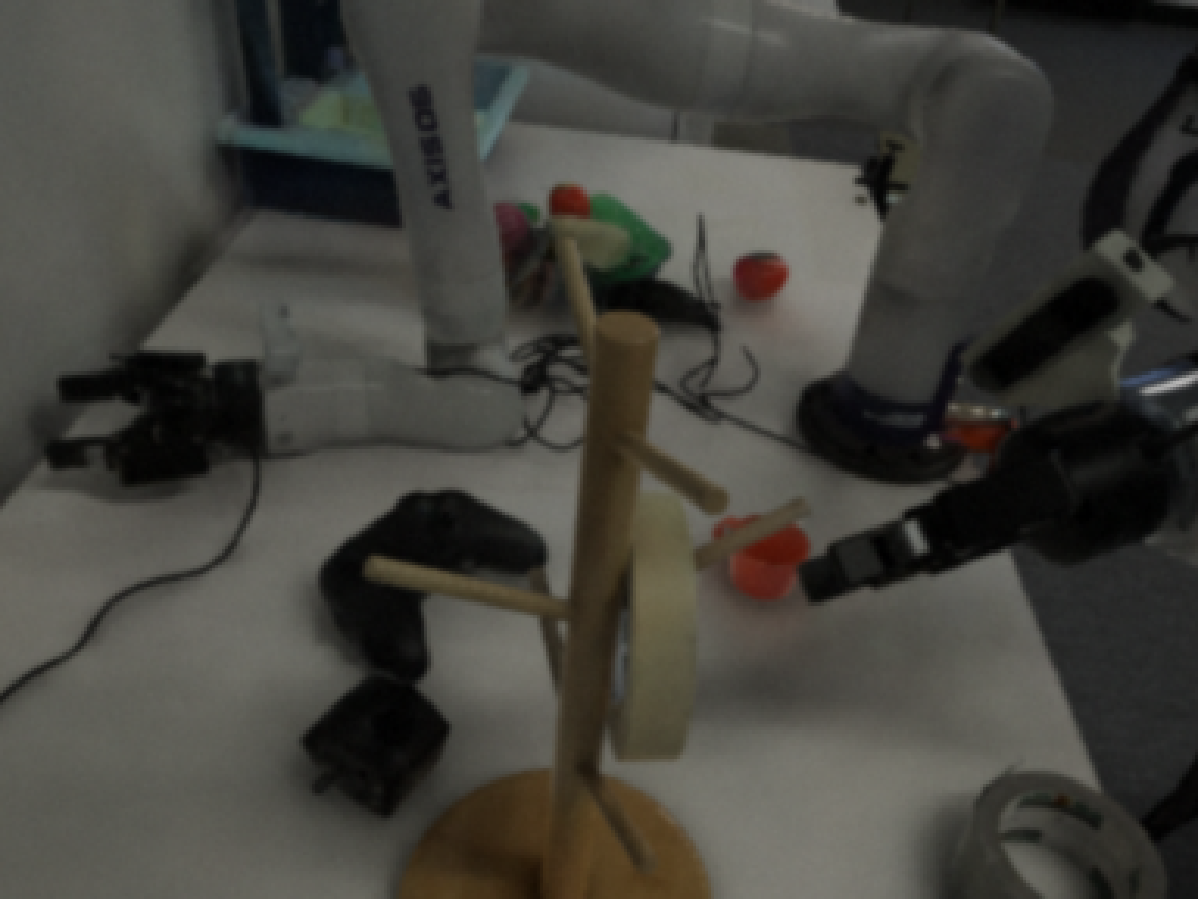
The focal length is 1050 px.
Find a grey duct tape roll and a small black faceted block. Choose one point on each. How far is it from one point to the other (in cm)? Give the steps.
Grey duct tape roll: pixel (1109, 831), depth ≈ 59.0 cm
Small black faceted block: pixel (363, 741), depth ≈ 56.3 cm
Offset in the image plane ≈ 41.4 cm
Depth offset = 59.0 − 56.3 = 2.7 cm
Straight-line distance = √(offset in the image plane² + depth offset²) = √(41.4² + 2.7²) = 41.5 cm
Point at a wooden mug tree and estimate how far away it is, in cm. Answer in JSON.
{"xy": [563, 841], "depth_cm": 50.5}
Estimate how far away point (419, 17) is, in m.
0.659
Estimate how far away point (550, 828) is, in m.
0.507
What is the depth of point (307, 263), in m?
1.117
